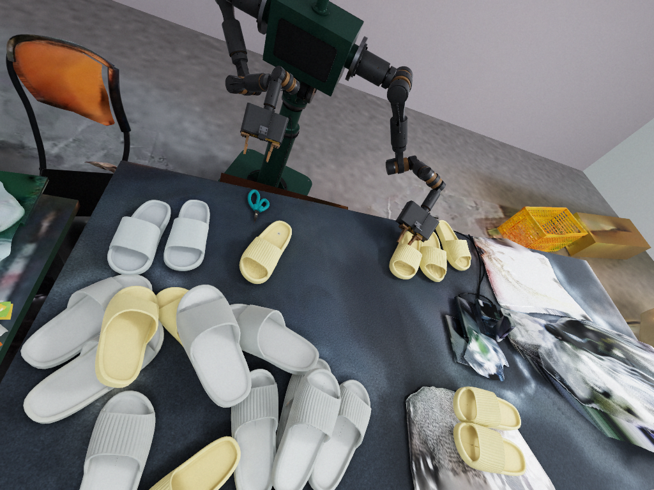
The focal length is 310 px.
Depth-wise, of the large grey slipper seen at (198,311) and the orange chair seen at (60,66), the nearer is the large grey slipper.
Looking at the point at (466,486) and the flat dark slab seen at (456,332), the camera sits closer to the point at (466,486).
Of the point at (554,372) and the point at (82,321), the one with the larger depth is the point at (554,372).
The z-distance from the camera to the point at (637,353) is 126.2 cm.
